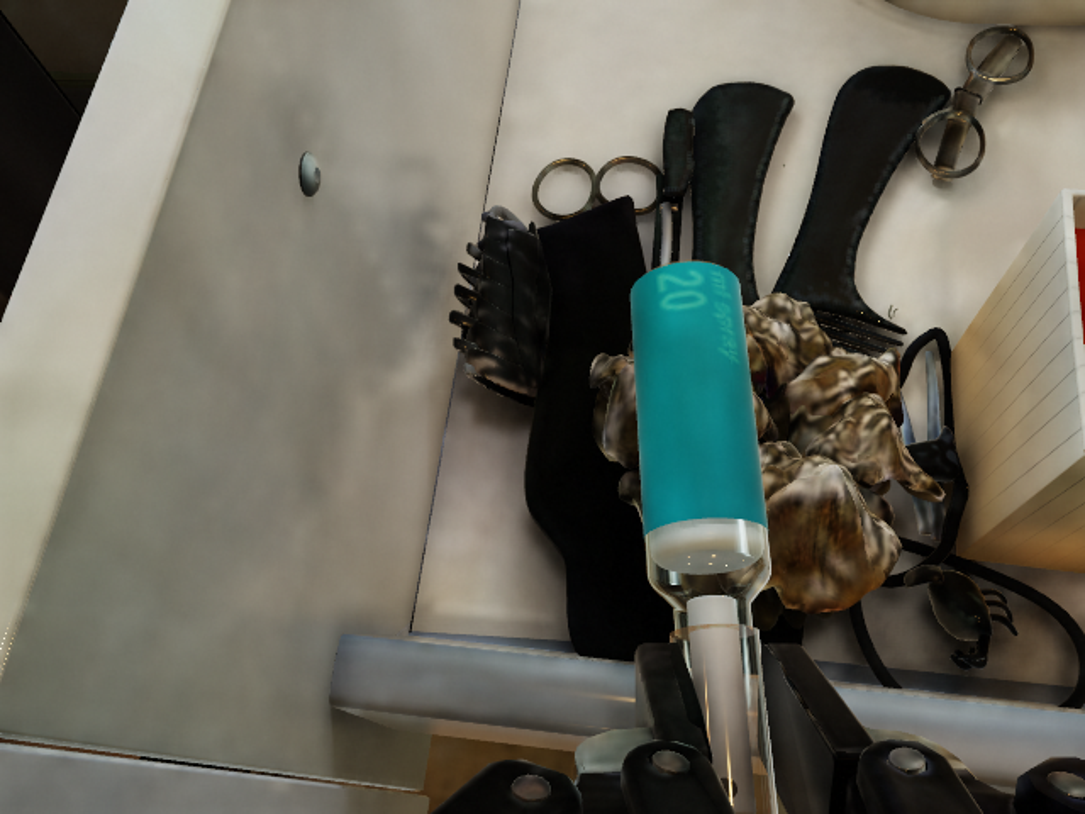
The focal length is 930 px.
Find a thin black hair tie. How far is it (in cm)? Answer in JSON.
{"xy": [1065, 618], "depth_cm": 27.1}
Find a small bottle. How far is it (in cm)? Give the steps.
Pixel: (702, 480)
Edge pixels: (645, 543), (767, 533)
Size in the image = √((767 − 645)² + (543 − 533)²) = 122 px
Real size ≈ 2.2 cm
Depth = focal length × real size / size in the image = 930 × 2.2 / 122 = 16.8 cm
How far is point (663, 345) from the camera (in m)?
0.183
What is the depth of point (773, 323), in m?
0.273
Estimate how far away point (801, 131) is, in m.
0.356
